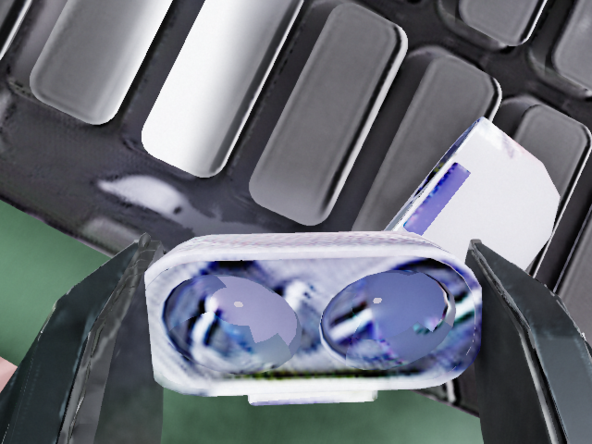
**Question:** how far away is pixel <247, 31> from the camera in this shot
In inches, please. Number only.
**Answer:** 6.6

**Question:** Which is farther out, pixel <138, 245> or pixel <321, 70>?
**Answer:** pixel <321, 70>

**Question:** Please report the distance between the lens and pixel <419, 269>. In inches, please. Number only.
**Answer:** 3.9

**Question:** How far does pixel <443, 105> lie from the point of view of this shot? In inches, please. Number only.
**Answer:** 6.9

